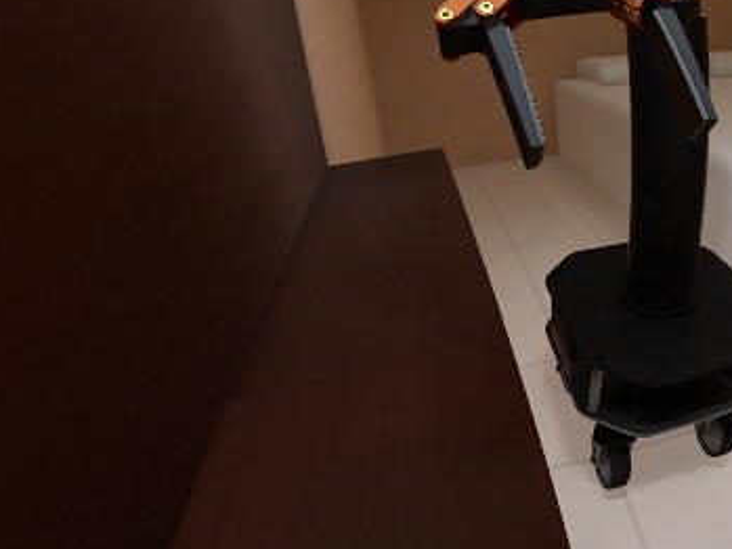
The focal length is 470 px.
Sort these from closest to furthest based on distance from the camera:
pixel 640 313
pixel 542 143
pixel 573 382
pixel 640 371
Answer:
pixel 542 143, pixel 640 371, pixel 640 313, pixel 573 382

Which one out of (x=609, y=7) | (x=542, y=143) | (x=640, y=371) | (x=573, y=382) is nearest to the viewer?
(x=542, y=143)

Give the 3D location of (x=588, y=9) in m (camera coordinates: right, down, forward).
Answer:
(0.114, -0.133, 0.195)

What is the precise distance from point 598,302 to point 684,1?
33.98 inches

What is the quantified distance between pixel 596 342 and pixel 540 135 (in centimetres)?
78.0

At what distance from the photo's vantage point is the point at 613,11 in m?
0.195

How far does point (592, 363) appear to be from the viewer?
78.6 cm

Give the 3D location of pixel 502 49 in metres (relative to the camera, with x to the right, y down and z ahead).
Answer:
(0.059, -0.097, 0.181)

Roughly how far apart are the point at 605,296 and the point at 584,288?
0.191ft

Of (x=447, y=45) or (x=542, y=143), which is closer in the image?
(x=542, y=143)

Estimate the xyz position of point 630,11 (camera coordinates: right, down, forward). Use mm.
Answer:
(139, -135, 193)

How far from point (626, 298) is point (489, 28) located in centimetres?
88.5

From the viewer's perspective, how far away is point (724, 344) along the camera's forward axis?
2.331ft

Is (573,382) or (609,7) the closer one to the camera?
(609,7)

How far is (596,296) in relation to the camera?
95.1cm

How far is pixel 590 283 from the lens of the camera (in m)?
0.996

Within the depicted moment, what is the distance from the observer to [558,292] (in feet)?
3.279

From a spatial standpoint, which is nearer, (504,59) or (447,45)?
(504,59)

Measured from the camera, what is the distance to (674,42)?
0.534ft

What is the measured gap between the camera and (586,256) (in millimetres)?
1098

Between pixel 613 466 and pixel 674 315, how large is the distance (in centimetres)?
34.1

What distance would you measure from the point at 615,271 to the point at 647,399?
324 millimetres

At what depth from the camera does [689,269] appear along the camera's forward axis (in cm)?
78.1
